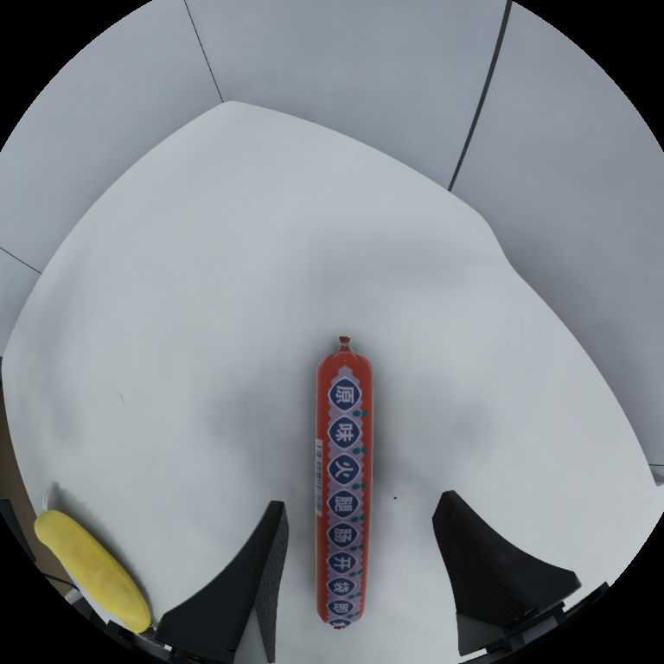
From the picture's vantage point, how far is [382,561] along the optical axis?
10.9 centimetres

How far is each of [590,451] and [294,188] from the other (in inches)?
12.29

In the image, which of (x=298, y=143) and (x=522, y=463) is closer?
(x=522, y=463)

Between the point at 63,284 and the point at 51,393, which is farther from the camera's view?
the point at 63,284

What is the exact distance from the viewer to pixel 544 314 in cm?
14.2

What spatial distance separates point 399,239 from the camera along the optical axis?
165 mm

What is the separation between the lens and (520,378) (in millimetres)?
133

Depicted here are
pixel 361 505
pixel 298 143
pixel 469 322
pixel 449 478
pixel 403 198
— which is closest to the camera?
pixel 361 505

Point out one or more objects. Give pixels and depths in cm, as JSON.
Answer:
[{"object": "red wrapped sausage stick", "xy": [342, 387], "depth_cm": 11.3}]

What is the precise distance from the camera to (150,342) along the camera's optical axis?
157mm

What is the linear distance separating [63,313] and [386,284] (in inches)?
13.06

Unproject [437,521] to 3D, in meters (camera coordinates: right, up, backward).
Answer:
(0.047, -0.085, -0.088)

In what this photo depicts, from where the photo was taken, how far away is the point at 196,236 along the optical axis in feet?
0.59

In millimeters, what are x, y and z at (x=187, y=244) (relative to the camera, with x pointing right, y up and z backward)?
(-116, 70, -179)

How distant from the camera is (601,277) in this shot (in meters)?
0.11

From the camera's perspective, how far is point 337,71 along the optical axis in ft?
0.45

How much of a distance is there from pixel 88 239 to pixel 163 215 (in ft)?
0.46

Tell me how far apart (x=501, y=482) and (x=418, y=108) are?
0.836 feet
